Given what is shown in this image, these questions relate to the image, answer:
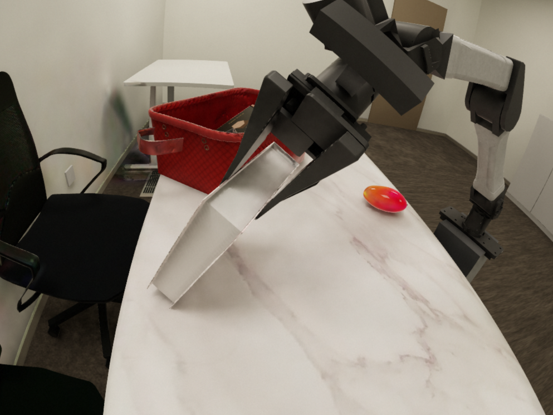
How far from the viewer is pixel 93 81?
145.2 centimetres

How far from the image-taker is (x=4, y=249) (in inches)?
19.09

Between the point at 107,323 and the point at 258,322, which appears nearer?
the point at 258,322

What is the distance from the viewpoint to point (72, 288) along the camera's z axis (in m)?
0.65

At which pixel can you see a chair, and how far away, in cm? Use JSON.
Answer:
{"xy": [97, 252], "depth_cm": 77.4}

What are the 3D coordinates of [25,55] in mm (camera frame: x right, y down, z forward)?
(-1024, -622, 741)

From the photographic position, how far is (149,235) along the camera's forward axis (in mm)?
481

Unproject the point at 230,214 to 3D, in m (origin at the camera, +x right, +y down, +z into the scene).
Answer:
(-0.040, 0.006, 0.251)

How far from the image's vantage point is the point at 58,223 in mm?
842

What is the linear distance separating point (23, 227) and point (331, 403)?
1146 mm

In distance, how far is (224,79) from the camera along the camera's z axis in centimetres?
166.3

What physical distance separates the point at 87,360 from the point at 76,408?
59.2 centimetres

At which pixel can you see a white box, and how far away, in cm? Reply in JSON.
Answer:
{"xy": [211, 240], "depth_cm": 26.8}

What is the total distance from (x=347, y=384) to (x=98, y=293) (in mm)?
680

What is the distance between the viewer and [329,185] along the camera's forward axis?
2.338 ft

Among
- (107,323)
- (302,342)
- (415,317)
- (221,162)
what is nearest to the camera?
(302,342)

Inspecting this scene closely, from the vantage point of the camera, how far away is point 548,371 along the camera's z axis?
0.91 metres

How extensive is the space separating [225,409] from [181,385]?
0.06 meters

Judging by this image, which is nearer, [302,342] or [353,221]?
[302,342]
